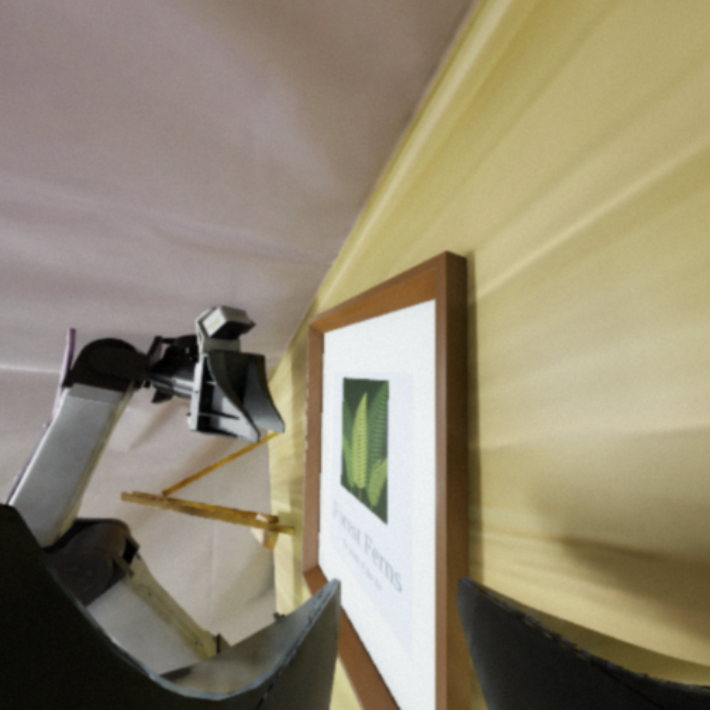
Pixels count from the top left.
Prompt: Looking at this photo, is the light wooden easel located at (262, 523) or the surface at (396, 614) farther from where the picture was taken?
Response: The light wooden easel located at (262, 523), by depth.

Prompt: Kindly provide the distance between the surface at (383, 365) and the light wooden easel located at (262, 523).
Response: 40.5 cm

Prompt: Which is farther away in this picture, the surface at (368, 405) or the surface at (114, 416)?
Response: The surface at (114, 416), it's more distant.

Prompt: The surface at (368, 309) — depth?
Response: It's roughly 22.8 cm from the lens.

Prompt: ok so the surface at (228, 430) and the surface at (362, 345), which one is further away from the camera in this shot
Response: The surface at (228, 430) sits farther back.

